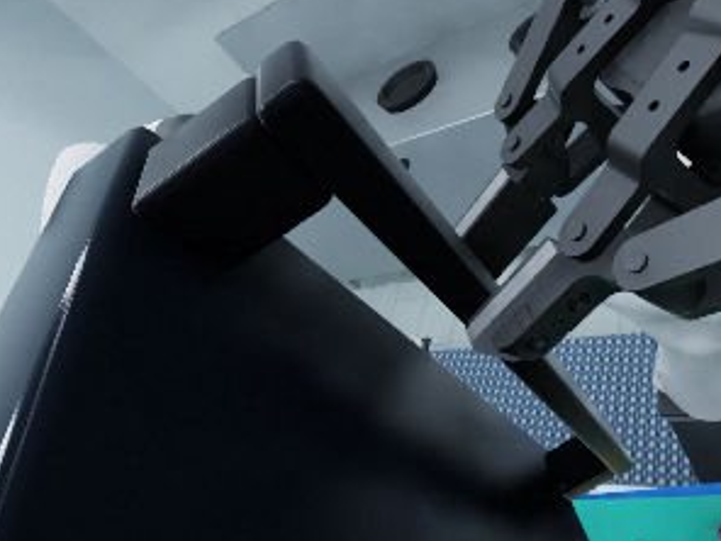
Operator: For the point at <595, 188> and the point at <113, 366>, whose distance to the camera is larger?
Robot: The point at <595, 188>
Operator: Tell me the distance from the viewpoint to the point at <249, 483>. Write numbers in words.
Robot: Eighty-one millimetres
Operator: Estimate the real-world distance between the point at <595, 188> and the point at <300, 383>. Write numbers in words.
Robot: Seventy-nine millimetres
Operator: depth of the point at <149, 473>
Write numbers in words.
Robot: Seventy-one millimetres
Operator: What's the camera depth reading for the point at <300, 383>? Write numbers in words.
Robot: One hundred nine millimetres
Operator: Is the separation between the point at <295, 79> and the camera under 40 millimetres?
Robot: No
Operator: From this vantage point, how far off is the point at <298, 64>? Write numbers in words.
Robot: Ninety-four millimetres
